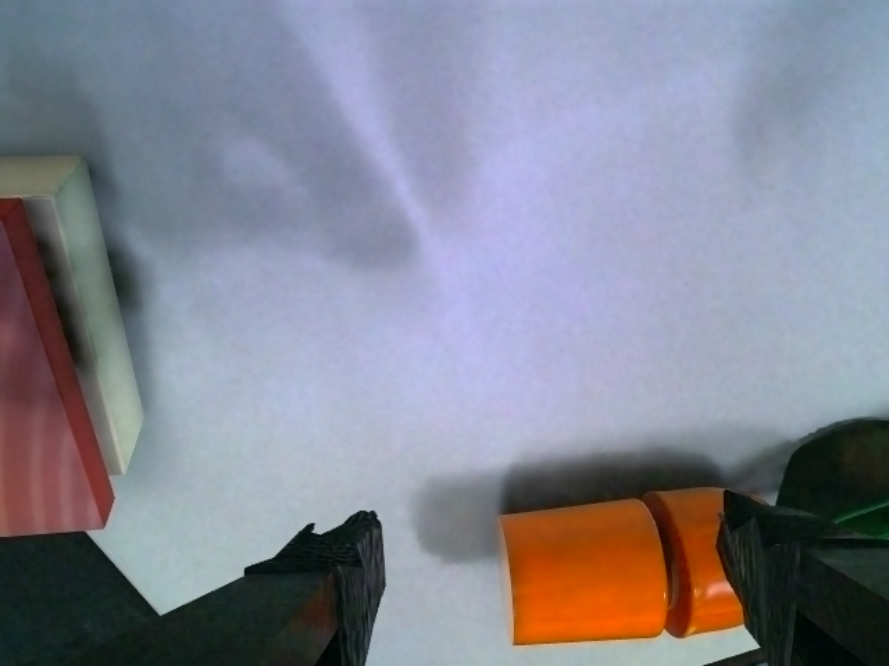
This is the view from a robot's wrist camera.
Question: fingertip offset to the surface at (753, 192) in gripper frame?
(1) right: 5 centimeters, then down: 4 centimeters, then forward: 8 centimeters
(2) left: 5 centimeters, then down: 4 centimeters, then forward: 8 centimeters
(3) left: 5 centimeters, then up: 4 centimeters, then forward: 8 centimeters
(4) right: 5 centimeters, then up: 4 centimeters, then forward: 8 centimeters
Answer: (4) right: 5 centimeters, then up: 4 centimeters, then forward: 8 centimeters

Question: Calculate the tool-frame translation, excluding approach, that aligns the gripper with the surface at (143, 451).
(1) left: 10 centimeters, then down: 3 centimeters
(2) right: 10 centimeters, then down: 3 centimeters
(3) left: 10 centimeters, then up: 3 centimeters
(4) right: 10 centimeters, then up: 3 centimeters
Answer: (1) left: 10 centimeters, then down: 3 centimeters

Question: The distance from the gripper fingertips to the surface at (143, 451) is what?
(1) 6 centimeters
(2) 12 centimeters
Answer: (2) 12 centimeters

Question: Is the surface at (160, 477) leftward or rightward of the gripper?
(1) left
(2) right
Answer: (1) left

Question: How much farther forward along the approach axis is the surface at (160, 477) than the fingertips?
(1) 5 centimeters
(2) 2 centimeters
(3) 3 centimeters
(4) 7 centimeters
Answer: (4) 7 centimeters

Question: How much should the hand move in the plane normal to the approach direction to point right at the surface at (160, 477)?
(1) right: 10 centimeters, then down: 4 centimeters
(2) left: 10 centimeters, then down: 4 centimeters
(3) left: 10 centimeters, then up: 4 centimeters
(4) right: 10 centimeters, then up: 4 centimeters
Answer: (2) left: 10 centimeters, then down: 4 centimeters

